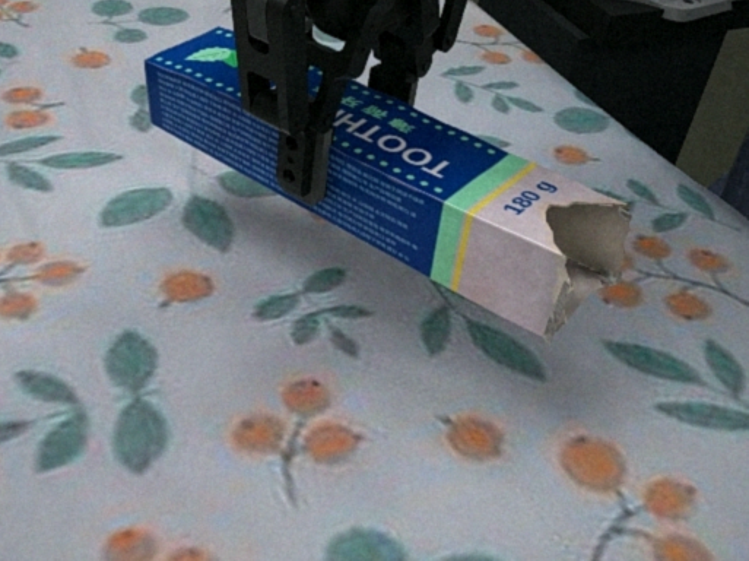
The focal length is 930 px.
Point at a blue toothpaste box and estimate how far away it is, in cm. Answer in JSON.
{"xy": [457, 234], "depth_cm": 35.6}
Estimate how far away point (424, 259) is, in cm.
37.6
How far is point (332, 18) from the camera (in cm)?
34.6
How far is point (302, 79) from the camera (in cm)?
34.0
